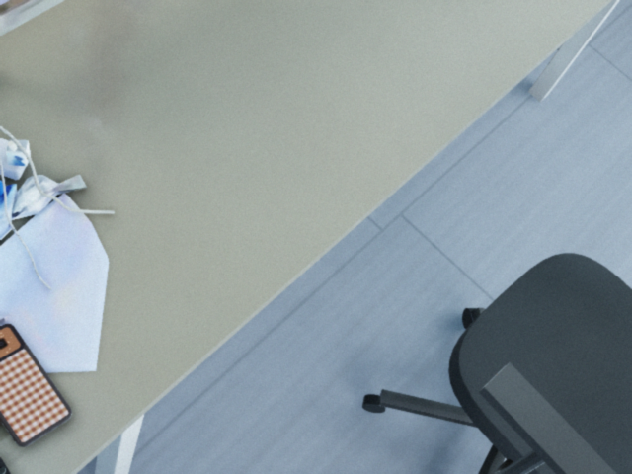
- What is the true 3D distance from the surface at [82, 50] to the surface at [617, 467] in feet?
= 4.1
- Please give distance of the surface at [571, 441] from the surface at [383, 365]. Give it in feet.
= 2.6
- Of the two, the surface at [383, 365] and the surface at [571, 441], which one is farther back?
= surface at [383, 365]
- Let me know the depth of the surface at [617, 467]. Give it in feet.
= 5.8
- Camera-to-surface at [82, 50] range in feet?
= 5.2
- Quick one: the surface at [378, 371] nearer the lens than the surface at [314, 130]?
= no
